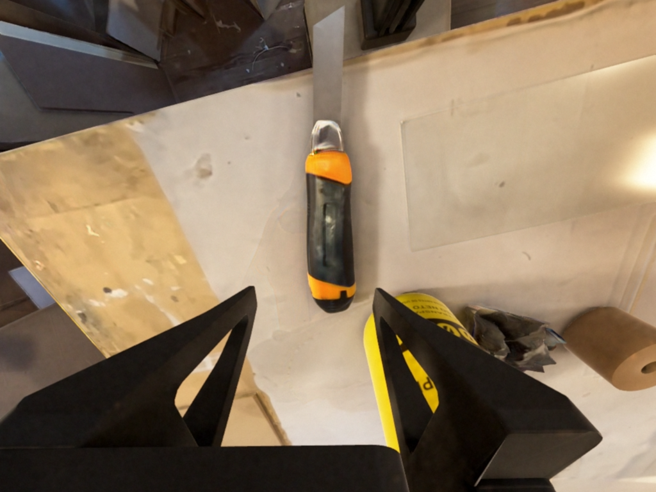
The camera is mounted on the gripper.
remaining stroke from the jaw tips to the brown paper tape roll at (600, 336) (millimetres) = 53
hand lateral shift for the brown paper tape roll (millimetres; count right as positive) = 284
the point at (308, 268) ahead of fingertips along the gripper's pointing direction (millimetres) = 69
tool-frame move to the translucent rectangular sheet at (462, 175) (millimetres; count right and up and forward as positive) = 119, 47, 90
fingertips to the point at (589, 325) (millimetres) = 310
tool tip to the point at (335, 207) (millimetres) = 76
tool-frame up/down offset to the brown paper tape roll (millimetres; use signs: + is up) = -105
